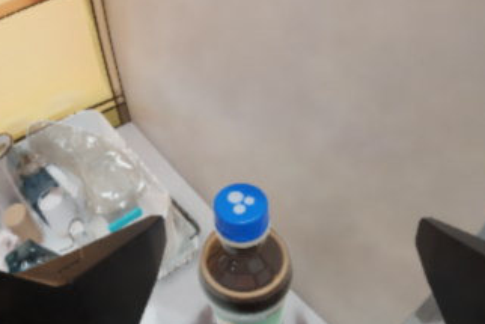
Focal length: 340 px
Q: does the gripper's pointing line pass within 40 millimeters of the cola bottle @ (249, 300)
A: no
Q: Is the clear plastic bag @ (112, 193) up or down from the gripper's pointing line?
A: down
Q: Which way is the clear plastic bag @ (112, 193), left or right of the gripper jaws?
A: left
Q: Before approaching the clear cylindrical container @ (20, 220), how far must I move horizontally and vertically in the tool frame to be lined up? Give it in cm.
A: left: 33.6 centimeters, then down: 12.8 centimeters
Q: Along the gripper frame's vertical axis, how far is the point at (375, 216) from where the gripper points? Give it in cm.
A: down: 4.6 centimeters
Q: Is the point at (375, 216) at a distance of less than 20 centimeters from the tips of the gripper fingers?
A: yes
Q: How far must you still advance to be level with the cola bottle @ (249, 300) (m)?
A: 0.062 meters
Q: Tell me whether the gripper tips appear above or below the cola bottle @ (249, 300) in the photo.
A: above
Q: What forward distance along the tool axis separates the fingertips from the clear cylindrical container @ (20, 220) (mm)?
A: 221 millimeters
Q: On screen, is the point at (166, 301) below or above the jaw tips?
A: below
